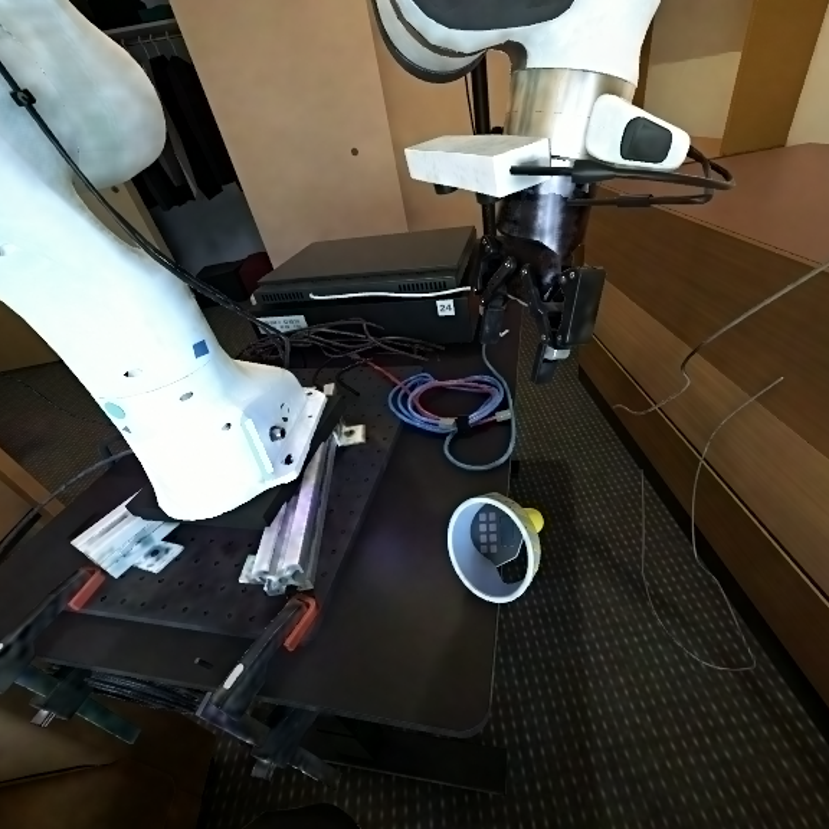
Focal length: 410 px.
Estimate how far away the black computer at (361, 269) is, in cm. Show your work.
Actual span ≈ 40.8 cm
Edge pixels: (257, 280), (469, 258)
Span in pixels = sqrt((469 - 257)^2 + (280 - 258)^2) = 213 px
Distance from the camera = focal length * actual span / span in pixels = 410 * 40.8 / 213 = 78.5 cm
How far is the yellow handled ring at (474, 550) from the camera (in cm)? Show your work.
Actual span ≈ 8.8 cm
Edge pixels: (473, 591), (513, 501)
Span in pixels = sqrt((513 - 473)^2 + (591 - 501)^2) = 98 px
Distance from the camera = focal length * actual span / span in pixels = 410 * 8.8 / 98 = 36.8 cm
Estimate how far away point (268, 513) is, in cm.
40.6
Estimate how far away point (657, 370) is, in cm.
115.3
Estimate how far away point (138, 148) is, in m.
0.322
